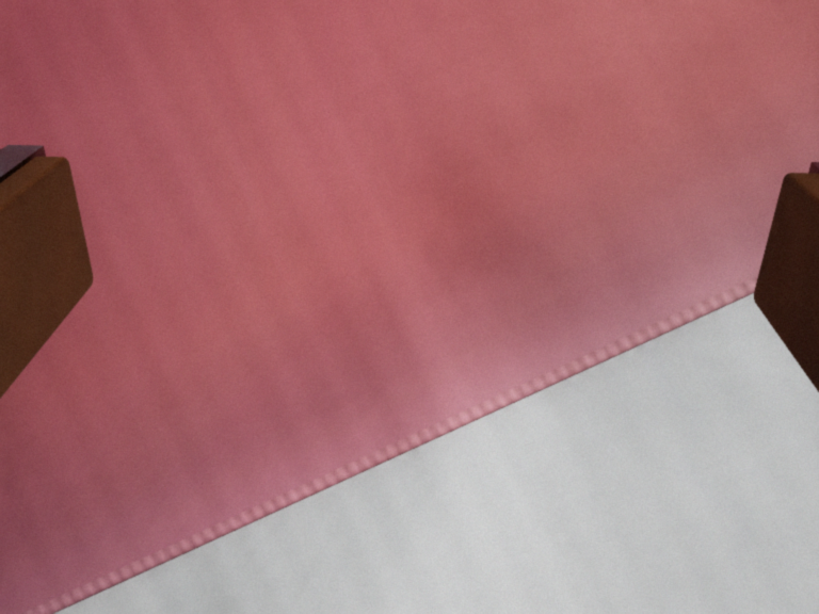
> If I wanted my jaws lined up with the surface at [508, 365], how far would I slide sideways?
0.6 inches right
> Determine if the end effector, advanced 0.53 inches along its pointing direction, would still be short of the surface at [697, 545]. Return a boolean.
true
> In this wrist-cam shot, is the surface at [697, 545] right of the fingers? Return a boolean.
true
> Would a 1 inch advance of the TCP along its approach vector fall short of the surface at [242, 181]? Return a boolean.
true
